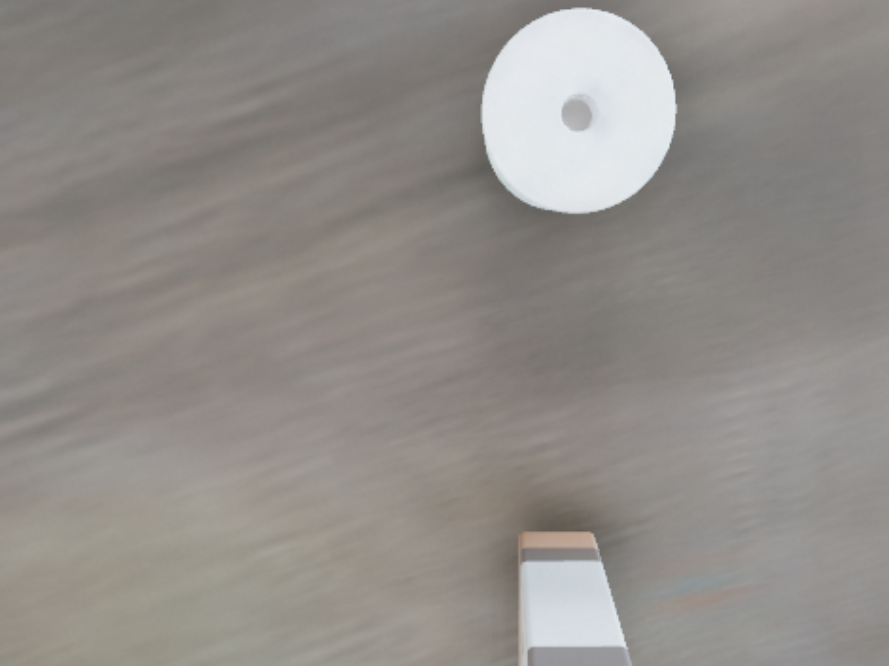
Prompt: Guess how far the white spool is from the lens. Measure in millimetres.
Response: 150

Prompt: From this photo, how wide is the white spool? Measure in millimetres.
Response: 29

